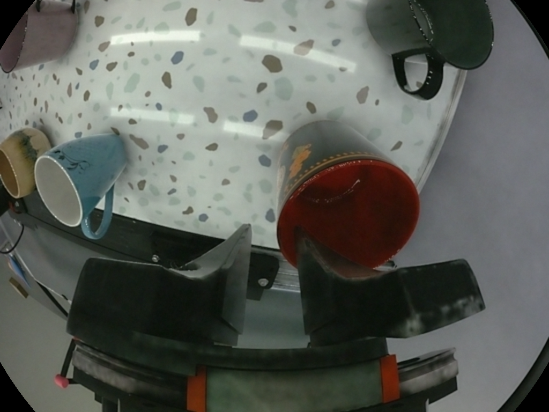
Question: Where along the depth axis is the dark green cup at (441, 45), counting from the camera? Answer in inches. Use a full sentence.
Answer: The depth of the dark green cup at (441, 45) is 5.0 in.

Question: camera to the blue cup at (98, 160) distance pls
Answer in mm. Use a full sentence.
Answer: Relative to the camera, the blue cup at (98, 160) sits at a depth of 164 mm.

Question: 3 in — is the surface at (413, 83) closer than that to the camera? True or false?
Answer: false

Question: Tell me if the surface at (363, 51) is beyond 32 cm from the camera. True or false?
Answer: false

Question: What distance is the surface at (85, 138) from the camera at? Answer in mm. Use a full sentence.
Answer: The depth of the surface at (85, 138) is 160 mm.

